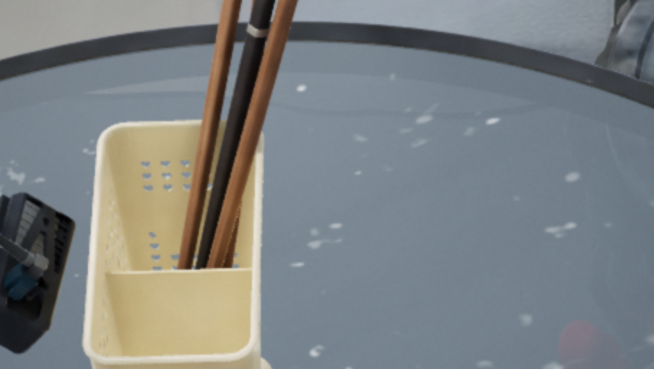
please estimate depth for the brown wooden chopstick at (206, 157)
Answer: Depth: 1.68 m.
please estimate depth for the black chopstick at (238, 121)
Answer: It's 1.66 m away.
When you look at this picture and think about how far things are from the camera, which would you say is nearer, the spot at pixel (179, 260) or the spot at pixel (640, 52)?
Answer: The spot at pixel (179, 260), by the look of it.
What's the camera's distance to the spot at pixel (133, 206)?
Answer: About 1.72 m from the camera.
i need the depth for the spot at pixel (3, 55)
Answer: Maybe 2.92 m.
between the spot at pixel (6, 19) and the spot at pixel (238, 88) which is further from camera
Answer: The farther one is the spot at pixel (6, 19).
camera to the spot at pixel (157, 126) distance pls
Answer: Maybe 1.68 m.
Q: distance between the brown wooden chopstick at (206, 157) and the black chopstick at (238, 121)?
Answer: I get 0.03 m.
